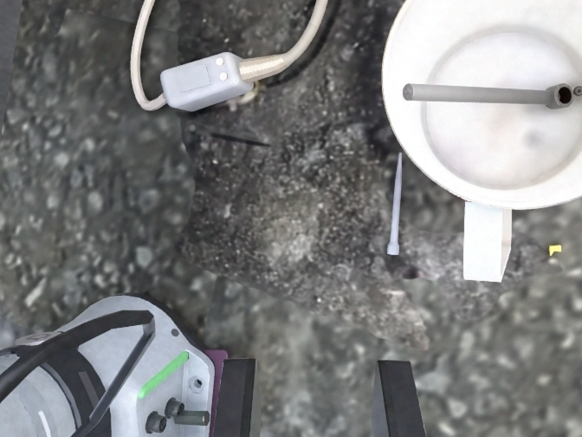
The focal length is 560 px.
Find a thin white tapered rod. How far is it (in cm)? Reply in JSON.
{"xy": [393, 247], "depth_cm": 47.8}
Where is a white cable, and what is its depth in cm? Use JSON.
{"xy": [223, 69], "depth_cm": 48.4}
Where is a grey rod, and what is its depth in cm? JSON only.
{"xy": [468, 94], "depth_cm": 34.1}
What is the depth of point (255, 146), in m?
0.53
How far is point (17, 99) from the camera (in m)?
0.61
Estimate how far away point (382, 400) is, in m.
0.11
